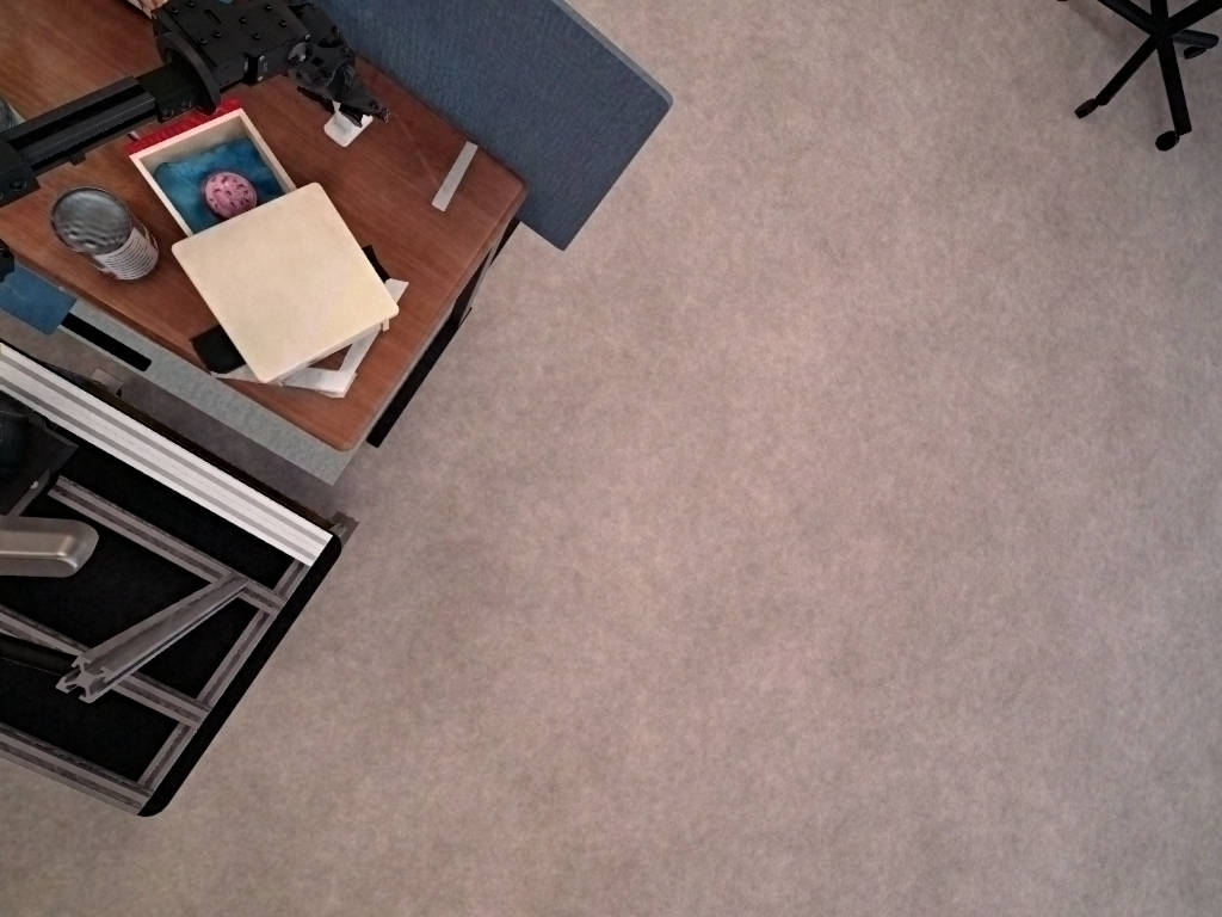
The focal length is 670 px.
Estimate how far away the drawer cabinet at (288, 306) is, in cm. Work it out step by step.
Actual span ≈ 15.3 cm
Edge pixels: (246, 211), (313, 362)
Span in pixels = √((313 - 246)² + (362 - 211)²) = 165 px
Distance = focal length · actual span / span in pixels = 670 · 15.3 / 165 = 62.1 cm
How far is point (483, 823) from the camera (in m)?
1.42
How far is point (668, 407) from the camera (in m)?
1.59
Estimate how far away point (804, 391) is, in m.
1.72
